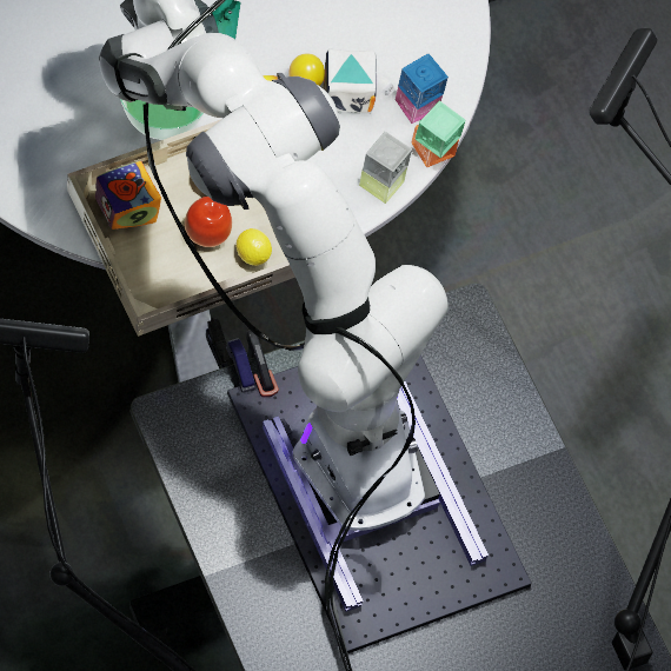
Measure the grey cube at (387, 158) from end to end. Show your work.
Physical span ≈ 7.3 cm
Edge pixels: (374, 178), (399, 141)
Span in the image = sqrt((399 - 374)^2 + (178 - 141)^2) = 45 px
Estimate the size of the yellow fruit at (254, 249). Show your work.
Physical span ≈ 5.8 cm
Edge pixels: (245, 230), (262, 263)
Span in the image = sqrt((262 - 245)^2 + (263 - 230)^2) = 37 px
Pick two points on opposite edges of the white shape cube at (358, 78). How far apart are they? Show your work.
Physical span ≈ 10.0 cm
Edge pixels: (357, 111), (360, 50)
Span in the image = sqrt((360 - 357)^2 + (111 - 50)^2) = 61 px
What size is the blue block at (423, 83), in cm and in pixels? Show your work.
Physical span ≈ 7.5 cm
Edge pixels: (411, 62), (434, 100)
Span in the image = sqrt((434 - 411)^2 + (100 - 62)^2) = 44 px
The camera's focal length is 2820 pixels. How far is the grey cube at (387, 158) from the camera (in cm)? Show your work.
Depth = focal length * physical span / span in the image = 2820 * 7.3 / 45 = 457.5 cm
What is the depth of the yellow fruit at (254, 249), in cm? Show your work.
Depth = focal length * physical span / span in the image = 2820 * 5.8 / 37 = 442.1 cm
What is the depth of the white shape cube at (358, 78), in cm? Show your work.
Depth = focal length * physical span / span in the image = 2820 * 10.0 / 61 = 462.3 cm
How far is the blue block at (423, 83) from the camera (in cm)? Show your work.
Depth = focal length * physical span / span in the image = 2820 * 7.5 / 44 = 480.7 cm
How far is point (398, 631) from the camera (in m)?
4.18
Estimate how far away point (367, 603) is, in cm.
419.9
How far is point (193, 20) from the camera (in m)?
4.18
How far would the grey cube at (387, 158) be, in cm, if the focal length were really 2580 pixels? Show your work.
Depth = focal length * physical span / span in the image = 2580 * 7.3 / 45 = 418.5 cm
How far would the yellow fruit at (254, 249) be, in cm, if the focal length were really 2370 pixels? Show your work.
Depth = focal length * physical span / span in the image = 2370 * 5.8 / 37 = 371.5 cm
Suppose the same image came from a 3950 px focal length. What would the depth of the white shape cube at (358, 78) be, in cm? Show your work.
Depth = focal length * physical span / span in the image = 3950 * 10.0 / 61 = 647.5 cm
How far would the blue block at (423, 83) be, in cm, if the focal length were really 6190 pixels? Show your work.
Depth = focal length * physical span / span in the image = 6190 * 7.5 / 44 = 1055.1 cm
